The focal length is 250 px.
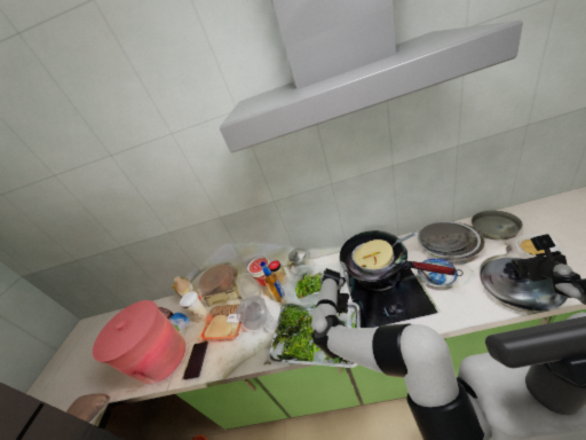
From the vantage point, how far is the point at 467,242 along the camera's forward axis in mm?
1163

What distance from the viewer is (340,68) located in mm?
730

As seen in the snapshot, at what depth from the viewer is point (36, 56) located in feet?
2.90

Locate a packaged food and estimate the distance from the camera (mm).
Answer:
[226, 319], 1268 mm

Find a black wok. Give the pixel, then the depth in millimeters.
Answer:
(397, 254), 1211 millimeters

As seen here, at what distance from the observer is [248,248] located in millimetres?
1428

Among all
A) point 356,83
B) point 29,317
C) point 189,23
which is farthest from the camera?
point 29,317

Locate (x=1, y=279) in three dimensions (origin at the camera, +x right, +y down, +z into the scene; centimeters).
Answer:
(-161.7, 32.7, 137.7)

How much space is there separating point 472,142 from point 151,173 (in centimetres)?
148.4

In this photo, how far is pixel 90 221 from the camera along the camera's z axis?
1277 millimetres

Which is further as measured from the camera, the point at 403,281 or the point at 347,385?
the point at 347,385

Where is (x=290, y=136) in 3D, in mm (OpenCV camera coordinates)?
(-13, -363, 1085)

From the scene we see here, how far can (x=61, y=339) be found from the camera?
157.1 cm

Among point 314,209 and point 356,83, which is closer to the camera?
point 356,83

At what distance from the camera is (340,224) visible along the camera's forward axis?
1363mm

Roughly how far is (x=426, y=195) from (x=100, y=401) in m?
1.84

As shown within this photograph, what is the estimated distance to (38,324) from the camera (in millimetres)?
1479

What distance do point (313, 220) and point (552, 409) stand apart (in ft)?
3.47

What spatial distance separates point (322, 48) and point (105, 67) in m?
0.80
